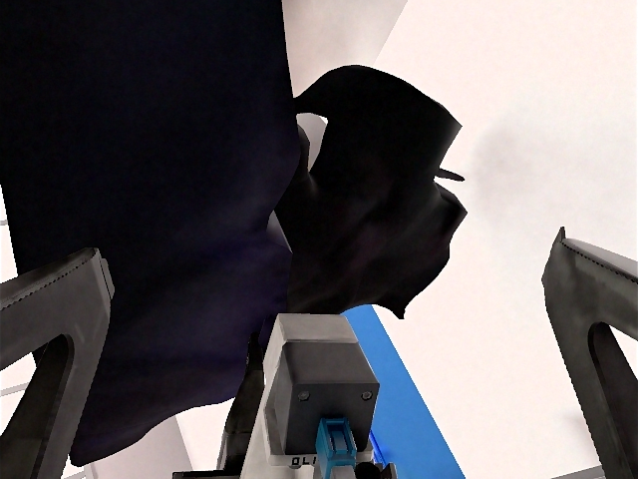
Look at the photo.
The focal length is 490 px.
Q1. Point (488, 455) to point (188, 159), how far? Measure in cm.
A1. About 53.6 cm, straight-line.

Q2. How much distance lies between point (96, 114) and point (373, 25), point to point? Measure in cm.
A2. Best guess: 73.1 cm.

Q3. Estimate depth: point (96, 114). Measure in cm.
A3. The depth is 18.2 cm.

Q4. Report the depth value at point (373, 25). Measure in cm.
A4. That's 82.1 cm.

